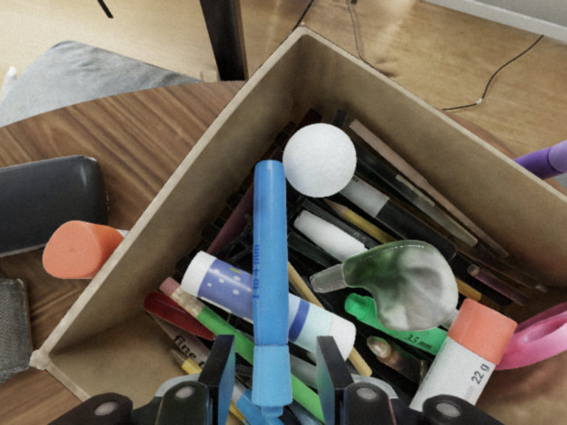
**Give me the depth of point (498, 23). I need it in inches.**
About 54.7 inches from the camera.

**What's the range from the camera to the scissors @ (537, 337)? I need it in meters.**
0.176 meters, roughly.

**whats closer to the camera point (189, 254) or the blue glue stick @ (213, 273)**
I'd say the blue glue stick @ (213, 273).

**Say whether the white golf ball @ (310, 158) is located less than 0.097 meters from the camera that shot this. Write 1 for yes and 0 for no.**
0

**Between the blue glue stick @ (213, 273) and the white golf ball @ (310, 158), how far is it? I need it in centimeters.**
Around 7.8 centimeters.

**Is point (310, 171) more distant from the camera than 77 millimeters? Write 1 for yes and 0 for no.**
1

